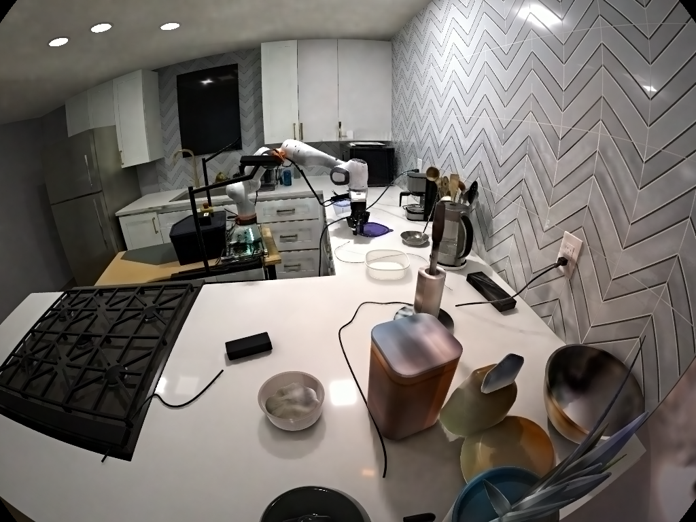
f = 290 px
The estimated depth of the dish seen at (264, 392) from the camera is 54.6 centimeters.
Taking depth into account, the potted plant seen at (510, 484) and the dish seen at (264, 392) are 48.3 centimeters apart.
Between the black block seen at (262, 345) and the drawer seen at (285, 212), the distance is 174.3 centimeters.
